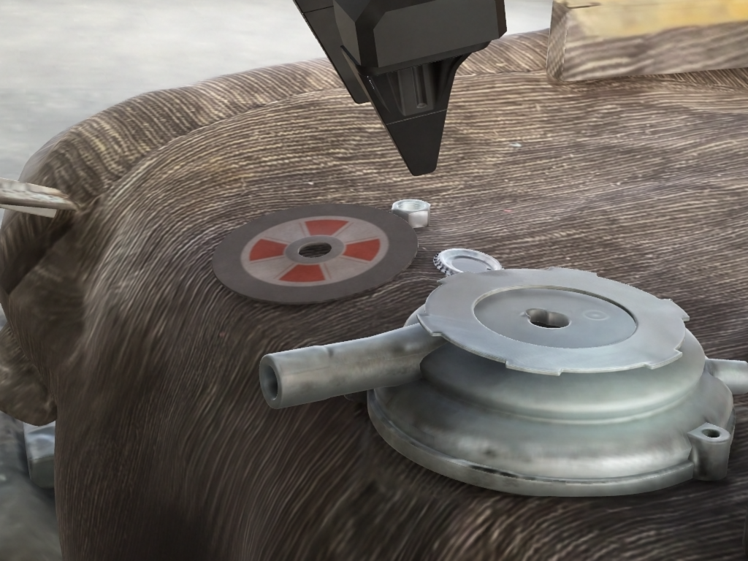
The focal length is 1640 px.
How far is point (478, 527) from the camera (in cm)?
57.9
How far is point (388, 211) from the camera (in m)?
0.850
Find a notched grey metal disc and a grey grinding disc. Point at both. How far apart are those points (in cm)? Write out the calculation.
Notched grey metal disc: at (665, 332), depth ≈ 62.4 cm
Grey grinding disc: at (369, 264), depth ≈ 76.4 cm
Difference in the image plane ≈ 11.6 cm
Depth difference = 76.4 - 62.4 = 14.0 cm
Distance = √(difference in the image plane² + depth difference²) = √(11.6² + 14.0²) = 18.2 cm
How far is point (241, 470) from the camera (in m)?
0.706
